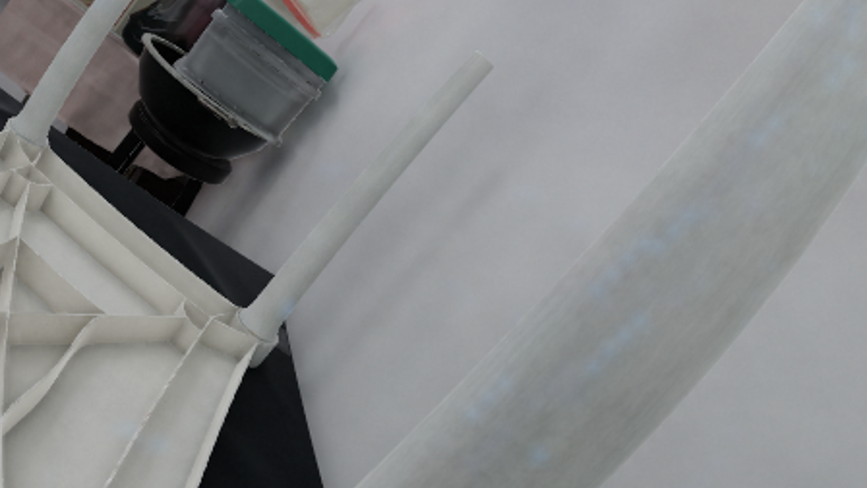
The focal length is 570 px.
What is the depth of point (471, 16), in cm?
95.0
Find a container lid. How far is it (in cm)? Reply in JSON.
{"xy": [287, 30], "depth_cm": 108.7}
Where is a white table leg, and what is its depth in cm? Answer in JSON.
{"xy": [494, 471], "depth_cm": 8.7}
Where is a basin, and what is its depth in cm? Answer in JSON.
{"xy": [157, 80], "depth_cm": 103.9}
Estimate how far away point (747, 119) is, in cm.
8.6
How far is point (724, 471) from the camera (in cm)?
29.9
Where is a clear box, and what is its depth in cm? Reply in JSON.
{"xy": [262, 86], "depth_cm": 111.9}
